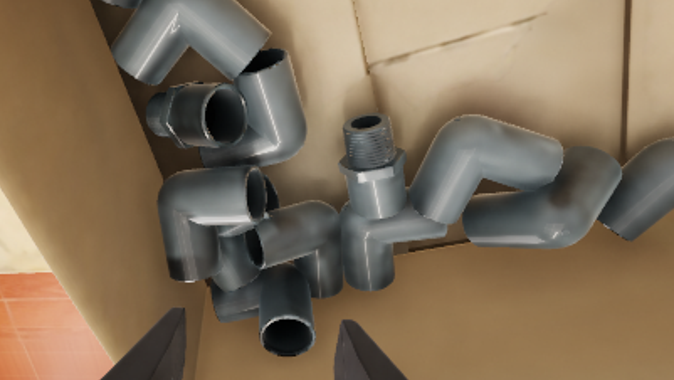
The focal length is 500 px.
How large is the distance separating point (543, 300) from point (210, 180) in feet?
0.500

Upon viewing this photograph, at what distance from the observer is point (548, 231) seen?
22.1 centimetres

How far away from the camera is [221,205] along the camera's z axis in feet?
0.646

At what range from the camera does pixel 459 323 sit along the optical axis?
9.18 inches

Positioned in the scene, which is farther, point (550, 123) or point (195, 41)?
point (550, 123)

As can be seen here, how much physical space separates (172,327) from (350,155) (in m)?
0.143

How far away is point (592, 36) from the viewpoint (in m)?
0.231

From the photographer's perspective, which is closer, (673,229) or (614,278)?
(614,278)

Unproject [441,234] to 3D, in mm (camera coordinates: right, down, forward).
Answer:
(44, 20, 241)

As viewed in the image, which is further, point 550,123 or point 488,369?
point 550,123

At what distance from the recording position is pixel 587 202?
223 millimetres

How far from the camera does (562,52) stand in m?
0.233

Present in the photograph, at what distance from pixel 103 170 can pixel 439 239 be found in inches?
6.93

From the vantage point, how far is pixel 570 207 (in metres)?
0.220

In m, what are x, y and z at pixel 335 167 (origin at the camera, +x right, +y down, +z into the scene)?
(-0.004, -0.011, 0.245)

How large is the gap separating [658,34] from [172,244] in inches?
8.49

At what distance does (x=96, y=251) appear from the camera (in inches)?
6.33

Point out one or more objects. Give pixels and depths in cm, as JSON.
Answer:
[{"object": "gray adapter", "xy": [384, 182], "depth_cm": 22.3}, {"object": "gray pipe elbow", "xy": [500, 155], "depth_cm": 22.2}]
